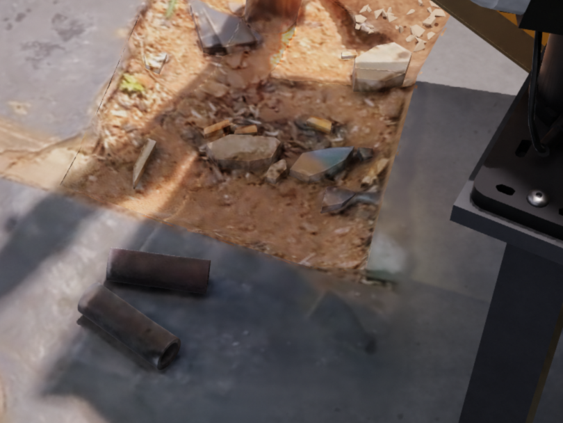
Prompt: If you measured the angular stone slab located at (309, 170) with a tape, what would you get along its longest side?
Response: 6 centimetres

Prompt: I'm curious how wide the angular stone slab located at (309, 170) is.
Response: 3 centimetres

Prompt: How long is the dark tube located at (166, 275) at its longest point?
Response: 8 centimetres

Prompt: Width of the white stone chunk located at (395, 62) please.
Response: 5 centimetres

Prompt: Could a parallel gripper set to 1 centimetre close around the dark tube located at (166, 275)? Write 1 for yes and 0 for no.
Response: 0

